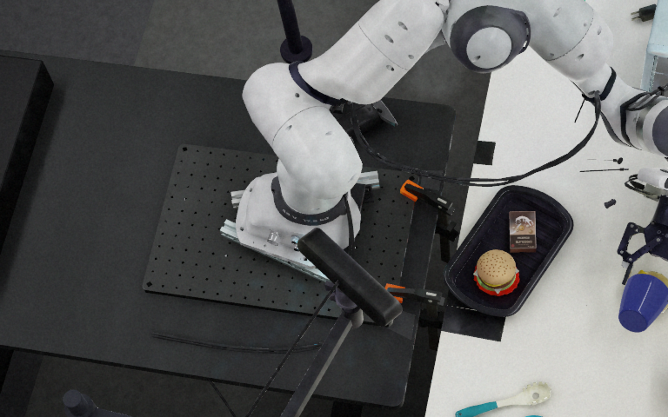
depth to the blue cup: 249 cm.
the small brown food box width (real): 5 cm.
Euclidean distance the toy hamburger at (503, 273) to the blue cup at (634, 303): 24 cm.
